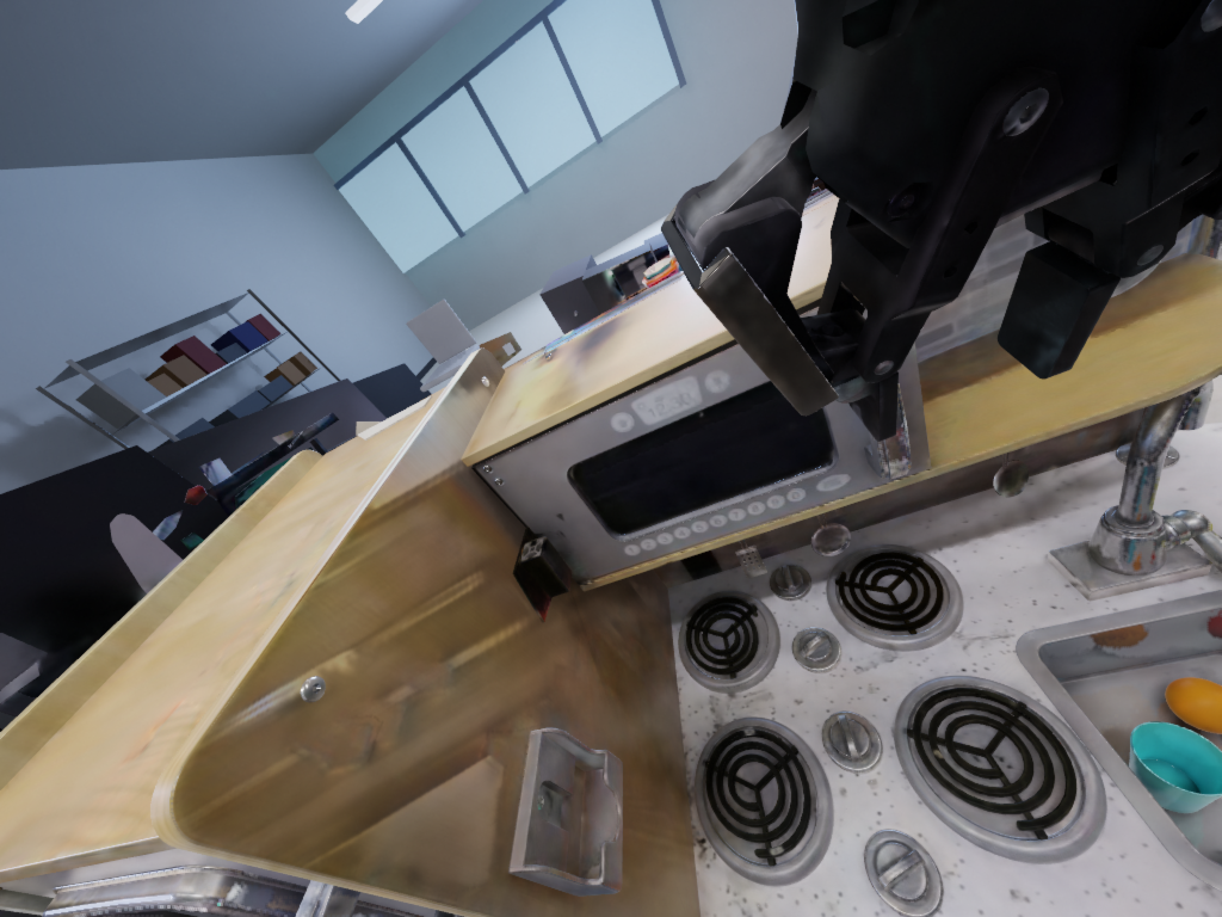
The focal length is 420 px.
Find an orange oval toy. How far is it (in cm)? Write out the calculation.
Location: (1198, 694)
Edges: (1193, 677), (1193, 727)
Size in pixels = 727 − 677 = 50 px
Physical size ≈ 4.0 cm
Depth = focal length × physical size / size in pixels = 420 × 4.0 / 50 = 33.6 cm
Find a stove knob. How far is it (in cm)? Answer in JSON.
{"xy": [894, 863], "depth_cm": 34.5}
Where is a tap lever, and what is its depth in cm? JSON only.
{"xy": [1186, 521], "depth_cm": 38.1}
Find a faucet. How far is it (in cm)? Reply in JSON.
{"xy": [1185, 410], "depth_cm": 32.4}
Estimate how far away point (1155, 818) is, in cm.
30.8
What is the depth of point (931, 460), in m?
0.330
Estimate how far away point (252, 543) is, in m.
0.385
